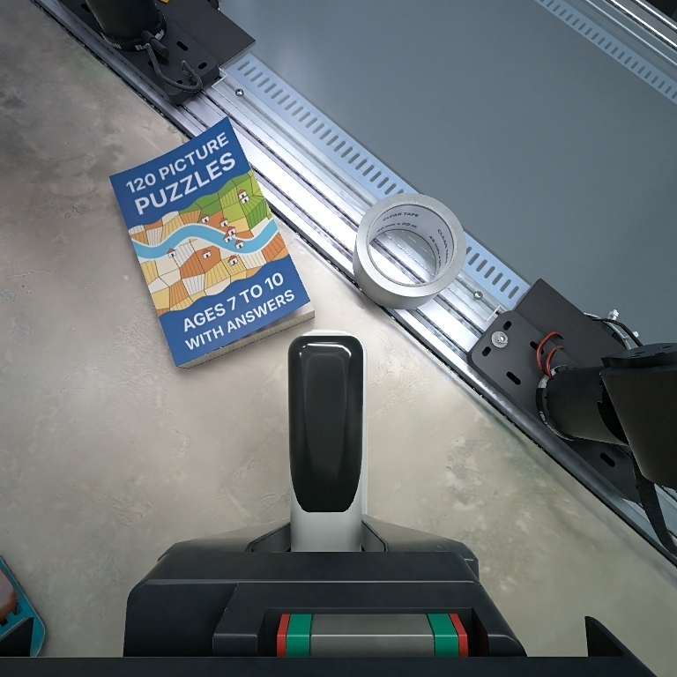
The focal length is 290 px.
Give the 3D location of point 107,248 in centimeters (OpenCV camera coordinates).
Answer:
(-22.6, -8.8, 28.3)

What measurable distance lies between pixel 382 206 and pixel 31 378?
34.7 centimetres

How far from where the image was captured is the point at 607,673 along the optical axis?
3.9cm

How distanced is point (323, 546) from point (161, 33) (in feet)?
1.642

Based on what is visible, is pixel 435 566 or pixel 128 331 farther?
pixel 128 331

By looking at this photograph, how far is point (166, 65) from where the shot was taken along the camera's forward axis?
0.315 metres

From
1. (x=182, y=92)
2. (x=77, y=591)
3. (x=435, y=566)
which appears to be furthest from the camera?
(x=182, y=92)

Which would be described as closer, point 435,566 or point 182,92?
point 435,566

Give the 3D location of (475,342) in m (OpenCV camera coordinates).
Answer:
(0.140, 0.004, 0.294)

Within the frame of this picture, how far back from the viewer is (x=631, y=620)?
0.829 ft

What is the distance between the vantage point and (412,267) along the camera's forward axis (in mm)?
305

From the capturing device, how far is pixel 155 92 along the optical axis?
324mm

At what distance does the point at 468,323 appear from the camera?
0.997 feet

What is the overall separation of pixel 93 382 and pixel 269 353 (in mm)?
156

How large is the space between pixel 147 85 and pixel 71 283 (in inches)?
9.51

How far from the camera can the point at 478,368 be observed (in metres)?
0.277

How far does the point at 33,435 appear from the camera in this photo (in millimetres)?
246
